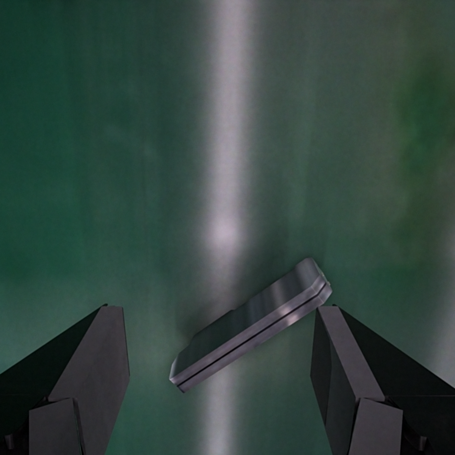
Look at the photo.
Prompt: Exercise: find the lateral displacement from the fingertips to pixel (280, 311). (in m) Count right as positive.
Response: +0.021

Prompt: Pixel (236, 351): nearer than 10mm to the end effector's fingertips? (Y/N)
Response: N

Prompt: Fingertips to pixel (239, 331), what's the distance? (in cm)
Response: 2.0

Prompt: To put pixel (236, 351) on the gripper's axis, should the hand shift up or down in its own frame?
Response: down

